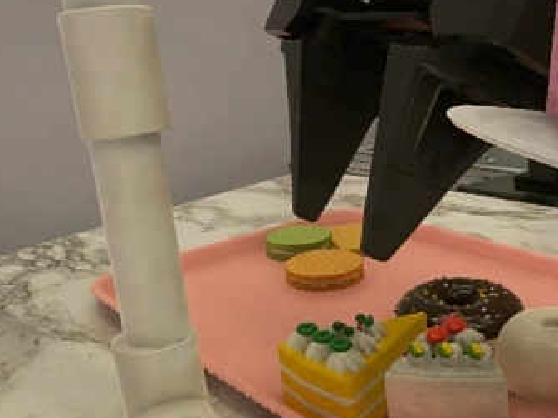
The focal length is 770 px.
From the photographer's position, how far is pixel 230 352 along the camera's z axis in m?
0.400

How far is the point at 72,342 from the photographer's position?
440 mm

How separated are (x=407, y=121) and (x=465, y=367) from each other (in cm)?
10.4

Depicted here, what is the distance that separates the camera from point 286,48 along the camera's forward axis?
33.8 cm

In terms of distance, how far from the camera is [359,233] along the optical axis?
1.805 feet

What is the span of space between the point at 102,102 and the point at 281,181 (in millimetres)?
505

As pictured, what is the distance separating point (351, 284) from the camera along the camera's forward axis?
0.471 metres

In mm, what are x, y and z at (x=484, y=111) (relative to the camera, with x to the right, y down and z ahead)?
(46, -22, 168)

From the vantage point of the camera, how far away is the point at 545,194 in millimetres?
639

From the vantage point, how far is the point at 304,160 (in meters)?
0.328

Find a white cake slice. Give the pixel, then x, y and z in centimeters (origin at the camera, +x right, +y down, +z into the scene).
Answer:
(444, 397), at (6.3, 7.2, 29.0)

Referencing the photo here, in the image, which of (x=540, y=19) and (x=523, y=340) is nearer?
(x=540, y=19)

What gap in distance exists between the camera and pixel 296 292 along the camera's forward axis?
0.471m

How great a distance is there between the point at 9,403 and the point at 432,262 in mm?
264

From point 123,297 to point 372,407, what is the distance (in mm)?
110

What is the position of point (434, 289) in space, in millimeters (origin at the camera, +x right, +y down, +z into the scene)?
(83, 43, 402)
